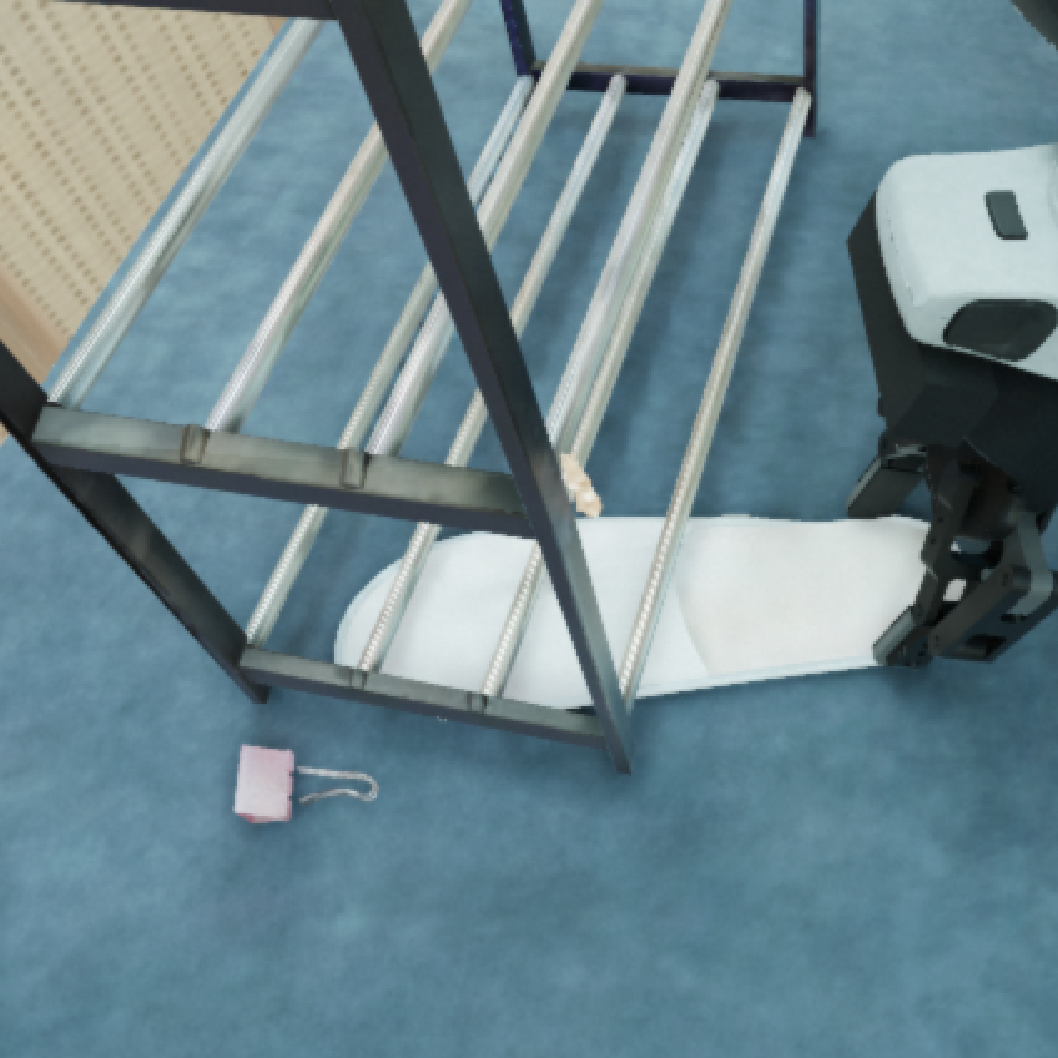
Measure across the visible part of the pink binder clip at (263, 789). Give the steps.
Real size ≈ 3.3 cm
Edges: (262, 823), (266, 748)
Apparent size = sqrt((266 - 262)^2 + (823 - 748)^2) = 75 px
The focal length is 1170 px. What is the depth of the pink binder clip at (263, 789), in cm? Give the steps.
Depth = focal length * real size / apparent size = 1170 * 3.3 / 75 = 51.5 cm
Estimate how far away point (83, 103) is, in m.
1.026
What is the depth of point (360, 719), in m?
0.532
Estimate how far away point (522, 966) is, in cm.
46.6
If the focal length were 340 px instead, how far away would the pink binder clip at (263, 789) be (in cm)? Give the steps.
Depth = focal length * real size / apparent size = 340 * 3.3 / 75 = 15.0 cm
